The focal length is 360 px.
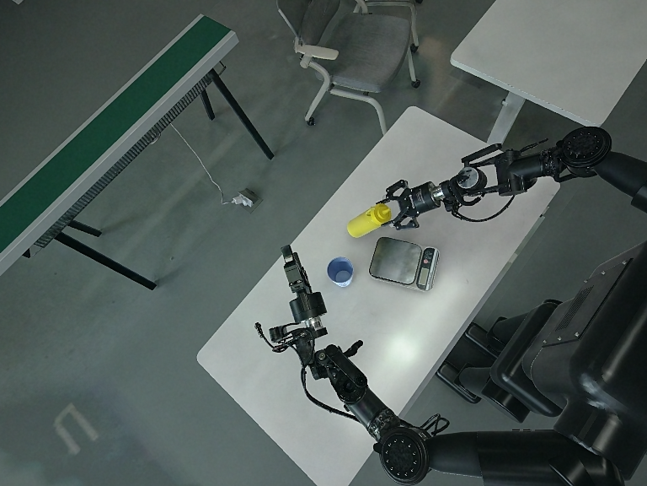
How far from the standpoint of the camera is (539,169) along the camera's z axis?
787mm

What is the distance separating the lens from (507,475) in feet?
1.728

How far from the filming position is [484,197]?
1218 mm

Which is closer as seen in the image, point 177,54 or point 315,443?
point 315,443

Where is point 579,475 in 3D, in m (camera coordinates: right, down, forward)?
(0.342, 0.311, 0.484)

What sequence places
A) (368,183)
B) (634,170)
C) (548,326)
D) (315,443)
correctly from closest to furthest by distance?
(634,170)
(548,326)
(315,443)
(368,183)

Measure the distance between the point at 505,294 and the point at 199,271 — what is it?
5.470ft

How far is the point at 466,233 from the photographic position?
118.6 centimetres

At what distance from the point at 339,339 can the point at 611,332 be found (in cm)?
73.1

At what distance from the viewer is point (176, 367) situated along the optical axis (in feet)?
6.349

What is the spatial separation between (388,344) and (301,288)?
0.485 meters

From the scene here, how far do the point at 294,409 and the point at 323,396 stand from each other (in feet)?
0.307

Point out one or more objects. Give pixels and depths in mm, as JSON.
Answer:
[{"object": "chair", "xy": [371, 62], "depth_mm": 1859}, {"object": "yellow squeeze bottle", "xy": [358, 224], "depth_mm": 1113}, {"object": "blue cup", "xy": [340, 276], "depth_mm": 1194}]

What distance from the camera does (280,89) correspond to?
8.147 ft

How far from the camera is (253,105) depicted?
247.1 centimetres

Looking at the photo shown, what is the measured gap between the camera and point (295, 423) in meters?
1.069

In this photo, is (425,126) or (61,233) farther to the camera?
(61,233)

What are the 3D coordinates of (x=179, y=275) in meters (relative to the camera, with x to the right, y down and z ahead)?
(-0.841, 0.190, 2.117)
